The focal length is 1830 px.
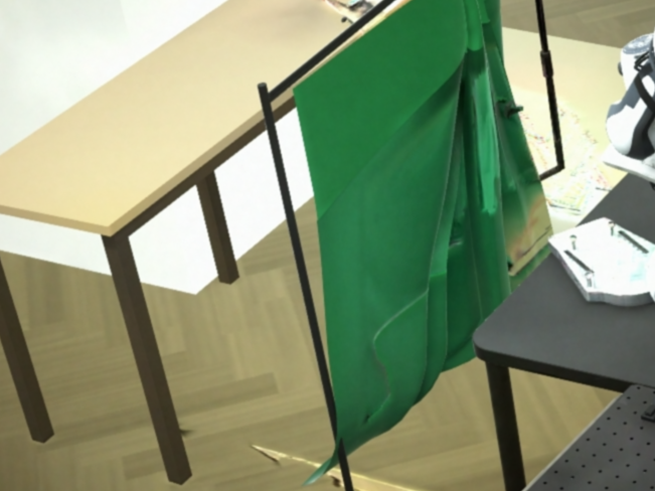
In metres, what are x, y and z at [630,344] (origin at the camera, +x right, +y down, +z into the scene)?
(0.507, 0.166, 3.062)

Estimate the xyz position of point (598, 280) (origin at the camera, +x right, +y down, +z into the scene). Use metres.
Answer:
(0.475, 0.061, 3.209)

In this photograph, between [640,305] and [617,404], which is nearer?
[617,404]

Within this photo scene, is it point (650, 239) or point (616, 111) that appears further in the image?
point (650, 239)

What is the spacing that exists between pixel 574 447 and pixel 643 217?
72.3 centimetres

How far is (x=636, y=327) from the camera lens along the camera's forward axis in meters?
3.103

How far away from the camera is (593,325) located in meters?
3.132

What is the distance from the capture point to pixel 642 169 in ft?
9.658

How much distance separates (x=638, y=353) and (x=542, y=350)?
0.532 ft

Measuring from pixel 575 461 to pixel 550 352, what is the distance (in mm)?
328

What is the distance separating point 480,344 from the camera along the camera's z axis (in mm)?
3143

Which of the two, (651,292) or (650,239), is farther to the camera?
(650,239)

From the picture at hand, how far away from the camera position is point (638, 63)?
8.815 ft

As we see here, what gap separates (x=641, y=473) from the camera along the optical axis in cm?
273.6

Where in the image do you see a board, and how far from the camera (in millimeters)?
[594,263], 3261 millimeters

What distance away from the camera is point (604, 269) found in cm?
323.7

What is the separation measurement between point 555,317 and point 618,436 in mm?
391

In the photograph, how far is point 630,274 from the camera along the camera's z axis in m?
3.208
